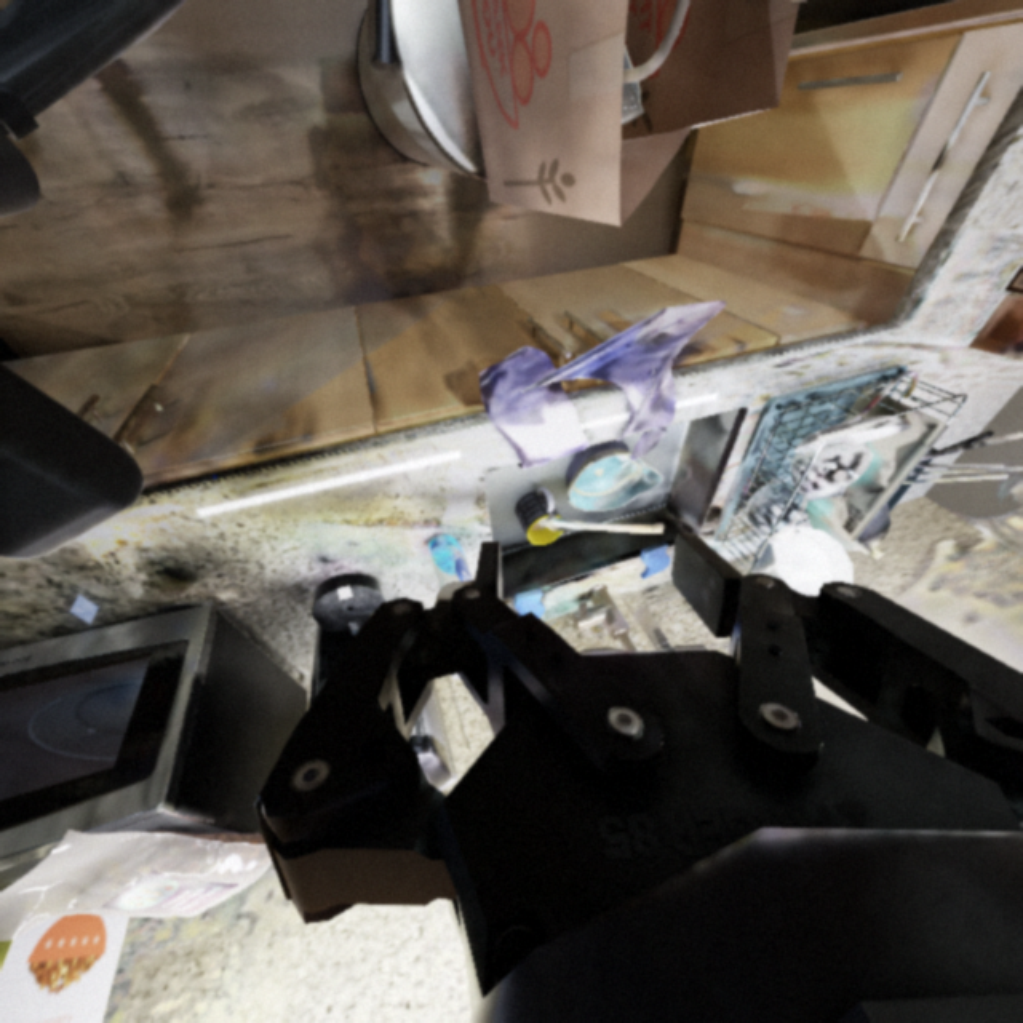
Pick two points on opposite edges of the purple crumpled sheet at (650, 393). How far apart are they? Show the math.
Actual size ≈ 17.4 cm
Opposite edges: (617, 335), (669, 425)
Apparent size = √((669 − 617)² + (425 − 335)²) = 104 px
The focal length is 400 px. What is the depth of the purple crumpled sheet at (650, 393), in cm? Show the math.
Depth = focal length × actual size / apparent size = 400 × 17.4 / 104 = 66.9 cm
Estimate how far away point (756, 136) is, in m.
0.934
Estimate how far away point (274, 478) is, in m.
0.536
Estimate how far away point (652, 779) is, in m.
0.063
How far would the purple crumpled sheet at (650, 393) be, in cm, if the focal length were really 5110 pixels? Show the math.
Depth = focal length × actual size / apparent size = 5110 × 17.4 / 104 = 854.9 cm
